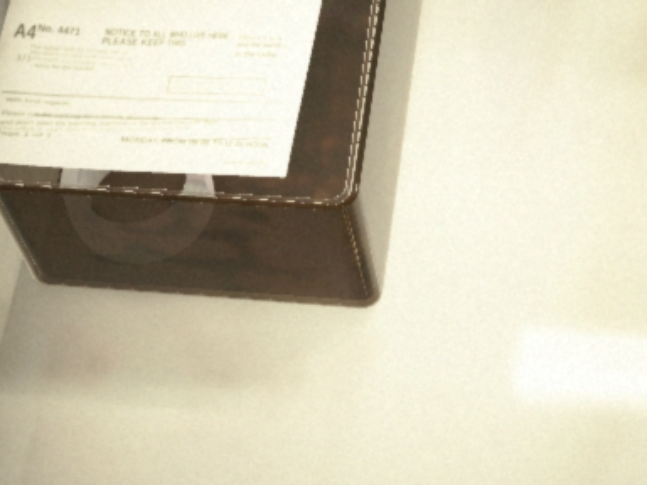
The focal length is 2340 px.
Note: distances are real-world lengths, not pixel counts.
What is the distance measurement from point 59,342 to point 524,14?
20.8 cm

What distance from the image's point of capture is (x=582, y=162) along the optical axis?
0.822 meters

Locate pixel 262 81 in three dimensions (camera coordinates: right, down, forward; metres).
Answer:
(-0.020, -0.053, 0.770)

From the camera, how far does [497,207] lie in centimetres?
81.8

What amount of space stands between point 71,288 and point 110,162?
0.083m

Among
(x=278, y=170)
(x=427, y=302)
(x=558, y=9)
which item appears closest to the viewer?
(x=278, y=170)

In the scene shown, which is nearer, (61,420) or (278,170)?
(278,170)

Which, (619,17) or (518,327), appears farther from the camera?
(619,17)

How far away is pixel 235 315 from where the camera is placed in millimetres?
815

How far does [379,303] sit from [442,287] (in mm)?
22

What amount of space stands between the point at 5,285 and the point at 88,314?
3.1 cm

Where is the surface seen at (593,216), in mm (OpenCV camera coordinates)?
(94, -9, 810)

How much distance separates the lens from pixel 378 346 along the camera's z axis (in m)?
0.799

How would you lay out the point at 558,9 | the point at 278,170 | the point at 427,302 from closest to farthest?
the point at 278,170 → the point at 427,302 → the point at 558,9

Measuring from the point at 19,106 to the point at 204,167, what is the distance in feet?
0.234

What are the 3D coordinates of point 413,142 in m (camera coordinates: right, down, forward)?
(0.032, -0.036, 0.839)

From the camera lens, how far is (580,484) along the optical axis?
29.91 inches

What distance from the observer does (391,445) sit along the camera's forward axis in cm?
77.9

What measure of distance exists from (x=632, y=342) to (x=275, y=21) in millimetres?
161

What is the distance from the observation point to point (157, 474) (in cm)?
78.9

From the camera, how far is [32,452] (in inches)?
31.56

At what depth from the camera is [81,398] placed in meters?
0.809

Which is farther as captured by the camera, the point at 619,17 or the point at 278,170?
the point at 619,17
